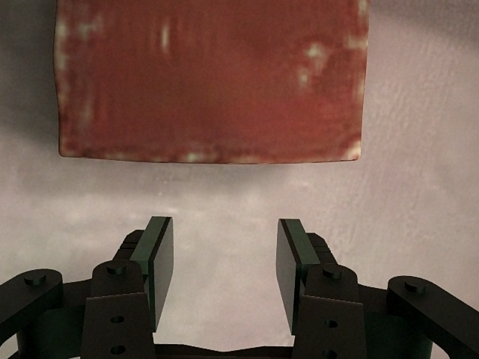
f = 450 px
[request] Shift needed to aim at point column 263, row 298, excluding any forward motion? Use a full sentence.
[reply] The alignment correction needed for point column 263, row 298 in the tool frame is 2.0 cm right and 5.8 cm down.
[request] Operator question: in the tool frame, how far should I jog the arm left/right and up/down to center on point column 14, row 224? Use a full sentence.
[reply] In the gripper's frame, pointing the fingers straight at point column 14, row 224 calls for a shift of 9.6 cm left and 1.1 cm down.
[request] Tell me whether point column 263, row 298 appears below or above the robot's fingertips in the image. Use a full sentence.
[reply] Point column 263, row 298 appears below the robot's fingertips in the image.
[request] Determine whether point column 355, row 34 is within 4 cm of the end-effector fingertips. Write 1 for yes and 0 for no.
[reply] 0
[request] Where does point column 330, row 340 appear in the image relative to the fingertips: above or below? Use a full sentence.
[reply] Point column 330, row 340 appears below the fingertips in the image.
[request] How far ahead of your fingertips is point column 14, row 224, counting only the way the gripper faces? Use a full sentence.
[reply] Moving straight along its axis, the tool tip reaches the level of point column 14, row 224 after 5.1 cm.
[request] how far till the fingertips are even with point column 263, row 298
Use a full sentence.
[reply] The gripper's remaining advance to be level with point column 263, row 298 is 6.8 cm.
